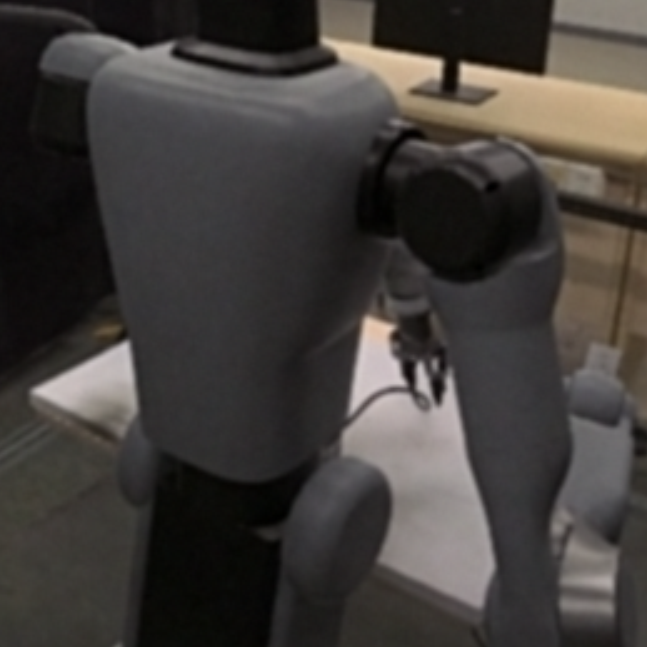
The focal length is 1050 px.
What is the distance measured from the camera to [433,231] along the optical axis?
2.657 ft

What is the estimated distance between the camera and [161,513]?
110.6cm

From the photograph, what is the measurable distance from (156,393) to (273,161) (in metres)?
0.289

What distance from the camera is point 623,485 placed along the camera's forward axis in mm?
1034

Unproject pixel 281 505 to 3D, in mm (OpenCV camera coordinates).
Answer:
(-42, 178, 1059)

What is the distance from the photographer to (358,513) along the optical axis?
1032mm

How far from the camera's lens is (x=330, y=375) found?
996 millimetres

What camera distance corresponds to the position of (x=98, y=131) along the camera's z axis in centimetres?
88.7

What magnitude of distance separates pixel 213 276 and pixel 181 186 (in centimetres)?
7.9

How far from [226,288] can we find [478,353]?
211 mm

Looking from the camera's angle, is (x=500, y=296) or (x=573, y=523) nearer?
(x=500, y=296)

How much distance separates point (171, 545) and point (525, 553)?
406 millimetres

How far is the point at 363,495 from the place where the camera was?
1.032m

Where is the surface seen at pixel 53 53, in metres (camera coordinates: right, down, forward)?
(-0.264, -0.263, 1.009)

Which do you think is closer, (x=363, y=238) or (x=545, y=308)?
(x=545, y=308)

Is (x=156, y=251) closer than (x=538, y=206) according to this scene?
No

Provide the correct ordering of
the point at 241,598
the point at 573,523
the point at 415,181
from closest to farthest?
the point at 415,181
the point at 573,523
the point at 241,598

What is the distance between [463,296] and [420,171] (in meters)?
0.102

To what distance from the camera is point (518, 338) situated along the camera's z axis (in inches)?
32.37

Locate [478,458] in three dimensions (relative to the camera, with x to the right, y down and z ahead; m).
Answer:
(0.124, 0.107, 0.860)

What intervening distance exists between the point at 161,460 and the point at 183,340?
233mm

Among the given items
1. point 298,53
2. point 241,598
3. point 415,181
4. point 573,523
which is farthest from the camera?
point 241,598

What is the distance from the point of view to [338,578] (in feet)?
3.401
